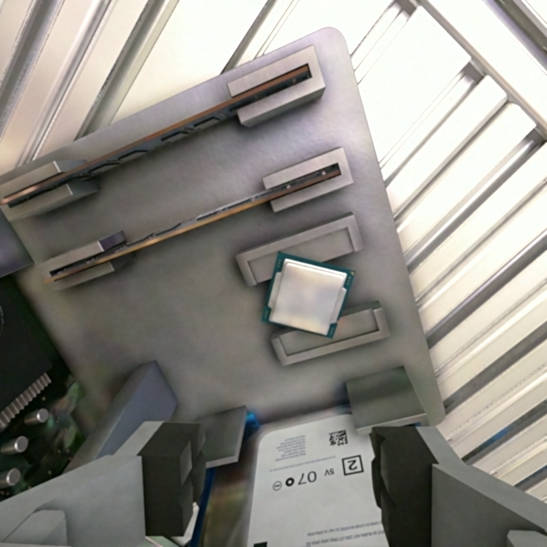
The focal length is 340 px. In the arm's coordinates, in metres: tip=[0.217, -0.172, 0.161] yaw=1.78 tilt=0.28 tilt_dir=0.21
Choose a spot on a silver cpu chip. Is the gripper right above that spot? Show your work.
Silver cpu chip: pixel (296, 289)
Where the gripper would land: (293, 307)
Offset right in the picture ≈ 0.001 m
Offset up in the picture ≈ 0.009 m
Picture right, in the arm's axes = (cos(yaw), sin(yaw)) = (cos(1.78), sin(1.78)) = (-0.208, 0.978)
Picture up, in the arm's axes = (-sin(yaw), cos(yaw)) = (-0.978, -0.208)
Move = offset right * picture right + offset up * picture up = 0.001 * (-0.208, 0.978) + 0.009 * (-0.978, -0.208) = (-0.009, -0.001) m
New position = tip + move = (0.217, -0.172) + (-0.009, -0.001) = (0.208, -0.173) m
Length of the move = sqrt((-0.009)^2 + (-0.001)^2) = 0.009 m
Lined up (within 0.02 m)? 0.009 < 0.02, so yes
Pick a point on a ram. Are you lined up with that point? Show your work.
Ram: pixel (237, 207)
Where the gripper would land: (293, 307)
Offset right in the picture ≈ -0.021 m
Offset up in the picture ≈ 0.051 m
Picture right, in the arm's axes = (cos(yaw), sin(yaw)) = (cos(1.78), sin(1.78)) = (-0.208, 0.978)
Picture up, in the arm's axes = (-sin(yaw), cos(yaw)) = (-0.978, -0.208)
Move = offset right * picture right + offset up * picture up = -0.021 * (-0.208, 0.978) + 0.051 * (-0.978, -0.208) = (-0.046, -0.031) m
New position = tip + move = (0.217, -0.172) + (-0.046, -0.031) = (0.171, -0.203) m
Length of the move = sqrt((-0.046)^2 + (-0.031)^2) = 0.055 m
Lined up (within 0.02 m)? 0.055 >= 0.02, so no
